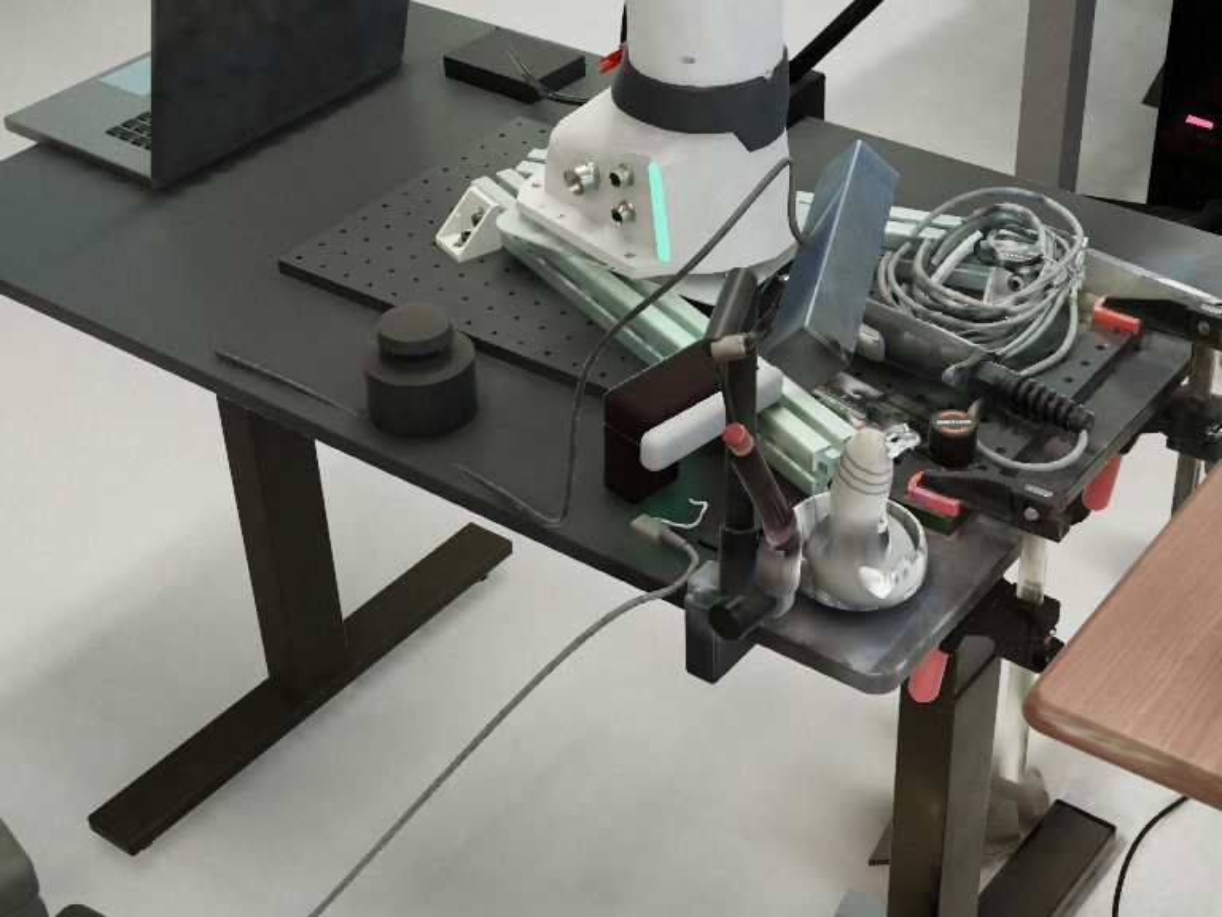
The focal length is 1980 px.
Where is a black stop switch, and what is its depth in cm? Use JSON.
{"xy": [406, 376], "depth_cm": 137.1}
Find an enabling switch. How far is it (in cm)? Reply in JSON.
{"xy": [980, 371], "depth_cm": 136.2}
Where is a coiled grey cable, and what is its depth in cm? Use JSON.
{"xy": [996, 217], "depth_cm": 146.8}
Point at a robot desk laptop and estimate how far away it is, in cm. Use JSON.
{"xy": [264, 56], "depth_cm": 172.1}
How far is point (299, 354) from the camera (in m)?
1.489
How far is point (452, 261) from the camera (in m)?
1.568
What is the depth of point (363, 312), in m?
1.534
